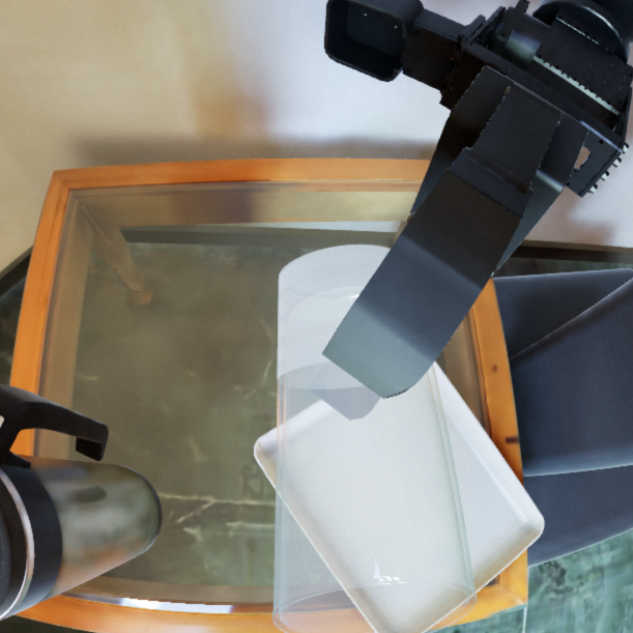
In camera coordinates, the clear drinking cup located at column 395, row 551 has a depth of 5 inches.
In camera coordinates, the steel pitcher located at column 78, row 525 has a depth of 9 inches.
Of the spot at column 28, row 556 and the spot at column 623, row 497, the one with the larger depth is the spot at column 623, row 497.
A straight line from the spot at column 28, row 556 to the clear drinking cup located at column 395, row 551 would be 7 inches long.
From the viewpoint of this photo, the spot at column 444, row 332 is 5 inches away.
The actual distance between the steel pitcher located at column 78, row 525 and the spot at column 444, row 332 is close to 10 inches.
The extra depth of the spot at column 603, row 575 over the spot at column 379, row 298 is 26 inches.
